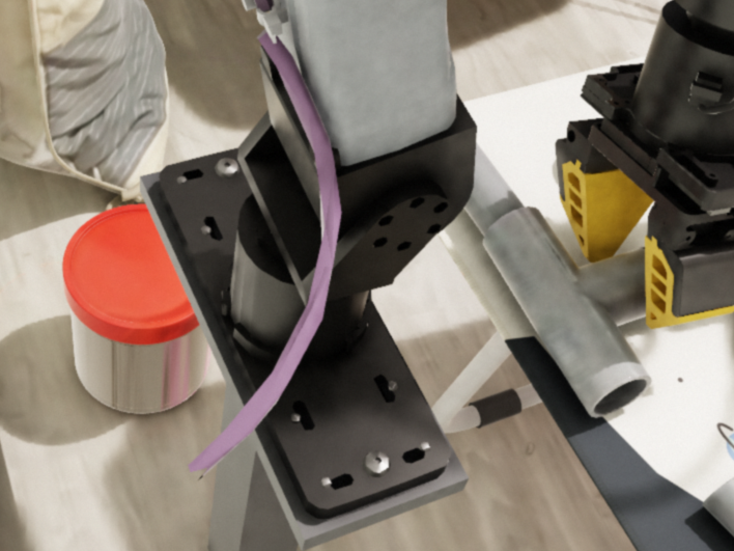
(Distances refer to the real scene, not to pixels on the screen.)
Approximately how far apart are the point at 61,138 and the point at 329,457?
454mm

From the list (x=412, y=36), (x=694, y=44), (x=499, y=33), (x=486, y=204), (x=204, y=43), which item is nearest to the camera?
(x=412, y=36)

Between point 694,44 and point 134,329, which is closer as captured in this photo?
point 694,44

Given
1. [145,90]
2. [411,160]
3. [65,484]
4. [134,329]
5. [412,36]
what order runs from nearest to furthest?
[412,36] < [411,160] < [134,329] < [65,484] < [145,90]

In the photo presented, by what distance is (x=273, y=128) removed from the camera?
0.50m

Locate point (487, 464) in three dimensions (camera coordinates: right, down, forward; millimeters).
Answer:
(90, 140, 879)

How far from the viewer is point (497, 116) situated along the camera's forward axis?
66.6 centimetres

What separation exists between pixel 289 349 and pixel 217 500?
0.34m

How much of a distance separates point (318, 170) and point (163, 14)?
75.4 cm

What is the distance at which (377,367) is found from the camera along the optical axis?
1.775 feet

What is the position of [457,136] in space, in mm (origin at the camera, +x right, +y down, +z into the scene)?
(34, -51, 438)

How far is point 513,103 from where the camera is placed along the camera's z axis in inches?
26.55

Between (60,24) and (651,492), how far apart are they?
0.50 metres

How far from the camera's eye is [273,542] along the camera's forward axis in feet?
2.38

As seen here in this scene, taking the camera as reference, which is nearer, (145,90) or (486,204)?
(486,204)

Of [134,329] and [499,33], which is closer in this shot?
[134,329]

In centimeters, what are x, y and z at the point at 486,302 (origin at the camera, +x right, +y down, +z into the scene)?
(5.9, 1.3, 58.8)

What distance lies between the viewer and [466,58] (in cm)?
114.4

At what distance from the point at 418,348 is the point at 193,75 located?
341mm

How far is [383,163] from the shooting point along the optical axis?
17.03 inches

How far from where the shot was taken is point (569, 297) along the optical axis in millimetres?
555

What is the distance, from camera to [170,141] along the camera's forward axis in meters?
1.02

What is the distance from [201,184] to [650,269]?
221 mm
